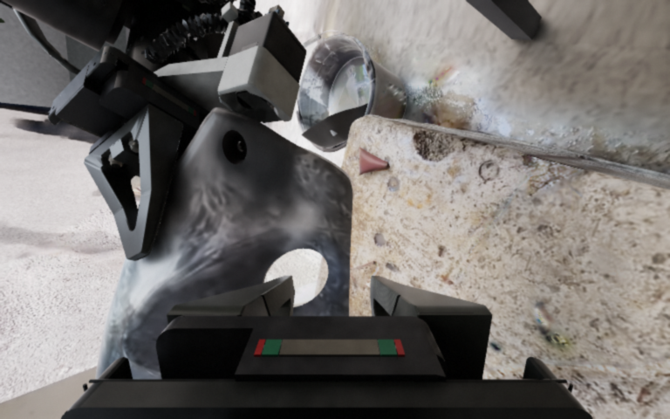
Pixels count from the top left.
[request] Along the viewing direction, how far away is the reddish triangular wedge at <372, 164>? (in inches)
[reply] 18.4
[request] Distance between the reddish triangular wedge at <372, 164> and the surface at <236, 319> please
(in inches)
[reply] 16.2
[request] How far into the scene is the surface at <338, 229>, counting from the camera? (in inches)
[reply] 6.8
